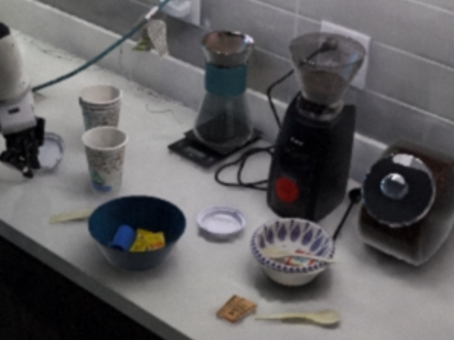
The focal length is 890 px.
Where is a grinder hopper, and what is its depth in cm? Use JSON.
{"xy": [343, 54], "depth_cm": 157.5}
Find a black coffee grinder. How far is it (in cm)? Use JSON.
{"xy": [305, 127], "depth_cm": 164.0}
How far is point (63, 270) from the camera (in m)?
1.629
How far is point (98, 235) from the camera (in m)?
1.615
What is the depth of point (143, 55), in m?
2.130
